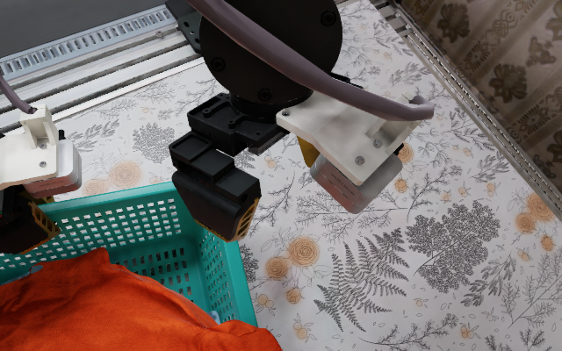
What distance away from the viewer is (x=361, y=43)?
718mm

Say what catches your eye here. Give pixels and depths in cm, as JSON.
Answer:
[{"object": "teal plastic basket", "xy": [244, 312], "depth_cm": 41.1}]

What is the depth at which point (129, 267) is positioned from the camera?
1.675 feet

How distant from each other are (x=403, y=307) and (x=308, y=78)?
0.47 metres

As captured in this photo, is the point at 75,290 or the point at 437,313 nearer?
the point at 75,290

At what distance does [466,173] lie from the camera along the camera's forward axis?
642 mm

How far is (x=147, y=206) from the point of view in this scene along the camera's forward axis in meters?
0.46

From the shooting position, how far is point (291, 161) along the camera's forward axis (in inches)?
23.92

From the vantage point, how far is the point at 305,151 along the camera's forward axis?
38.3 cm

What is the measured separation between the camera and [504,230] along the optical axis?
0.61 m

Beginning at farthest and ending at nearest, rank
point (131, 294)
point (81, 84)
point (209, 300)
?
point (81, 84)
point (209, 300)
point (131, 294)

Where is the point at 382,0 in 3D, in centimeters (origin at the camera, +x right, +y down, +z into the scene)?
(18.6, -32.1, 79.4)

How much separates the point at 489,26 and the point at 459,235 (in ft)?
1.13

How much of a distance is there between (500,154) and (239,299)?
0.47 metres

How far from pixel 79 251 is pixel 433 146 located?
1.646 feet

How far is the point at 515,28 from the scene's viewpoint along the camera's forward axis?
657 mm

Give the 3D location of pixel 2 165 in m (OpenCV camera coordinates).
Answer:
(-0.227, -0.008, 0.354)

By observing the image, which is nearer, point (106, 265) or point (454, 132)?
point (106, 265)
